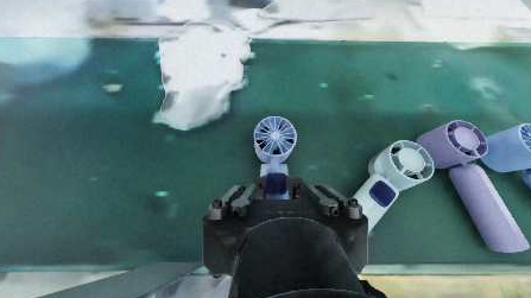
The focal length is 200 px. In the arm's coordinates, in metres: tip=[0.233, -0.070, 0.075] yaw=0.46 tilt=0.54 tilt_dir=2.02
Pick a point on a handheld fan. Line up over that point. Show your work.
Handheld fan: at (525, 138)
Where the gripper would land: (275, 180)
Error right in the picture ≈ 0.327 m
Error up in the picture ≈ 0.048 m
Picture right, in the arm's axes = (cos(yaw), sin(yaw)) = (cos(0.46), sin(0.46)) = (0.896, 0.444)
Picture up, in the arm's axes = (-sin(yaw), cos(yaw)) = (-0.444, 0.896)
Move = error right × picture right + error up × picture up = 0.327 × (0.896, 0.444) + 0.048 × (-0.444, 0.896) = (0.272, 0.188) m
Goal = tip + move = (0.233, -0.070) + (0.272, 0.188) = (0.505, 0.118) m
Length of the move = √(0.272² + 0.188²) = 0.331 m
Lined up before moving (within 0.02 m)? 0.331 ≥ 0.02, so no
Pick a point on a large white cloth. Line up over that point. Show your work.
Large white cloth: at (187, 63)
Where the gripper would land: (275, 180)
Error right in the picture ≈ -0.150 m
Error up in the picture ≈ 0.205 m
Picture right, in the arm's axes = (cos(yaw), sin(yaw)) = (cos(0.46), sin(0.46)) = (0.896, 0.444)
Picture up, in the arm's axes = (-sin(yaw), cos(yaw)) = (-0.444, 0.896)
Move = error right × picture right + error up × picture up = -0.150 × (0.896, 0.444) + 0.205 × (-0.444, 0.896) = (-0.225, 0.117) m
Goal = tip + move = (0.233, -0.070) + (-0.225, 0.117) = (0.008, 0.047) m
Length of the move = √((-0.225)² + 0.117²) = 0.254 m
Lined up before moving (within 0.02 m)? 0.254 ≥ 0.02, so no
